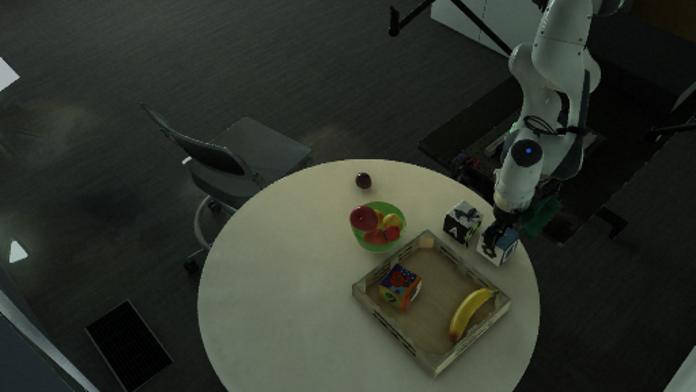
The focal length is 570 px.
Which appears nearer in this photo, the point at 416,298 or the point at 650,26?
the point at 416,298

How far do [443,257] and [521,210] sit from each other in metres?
0.297

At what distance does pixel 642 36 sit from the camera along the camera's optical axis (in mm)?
2257

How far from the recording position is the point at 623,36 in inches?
88.89

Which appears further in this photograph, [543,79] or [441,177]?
[441,177]

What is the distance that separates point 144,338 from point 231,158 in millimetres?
1077

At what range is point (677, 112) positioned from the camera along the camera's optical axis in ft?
6.873

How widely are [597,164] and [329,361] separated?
1.158 m

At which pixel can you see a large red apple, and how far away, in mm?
(358, 217), 1539 mm

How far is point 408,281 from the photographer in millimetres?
1451

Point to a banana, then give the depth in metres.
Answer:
(464, 312), 1.438 metres

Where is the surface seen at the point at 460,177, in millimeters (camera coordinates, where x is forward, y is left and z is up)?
(1896, -375, 61)

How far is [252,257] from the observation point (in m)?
1.606

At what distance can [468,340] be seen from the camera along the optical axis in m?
1.394

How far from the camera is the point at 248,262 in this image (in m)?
1.597

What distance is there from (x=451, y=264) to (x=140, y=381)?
1.611 m

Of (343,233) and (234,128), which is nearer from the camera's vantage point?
(343,233)

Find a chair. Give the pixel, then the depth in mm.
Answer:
[246, 154], 2496 mm

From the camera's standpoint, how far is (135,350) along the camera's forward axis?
2.563 m

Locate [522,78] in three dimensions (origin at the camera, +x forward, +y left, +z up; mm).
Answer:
(1650, -509, 342)
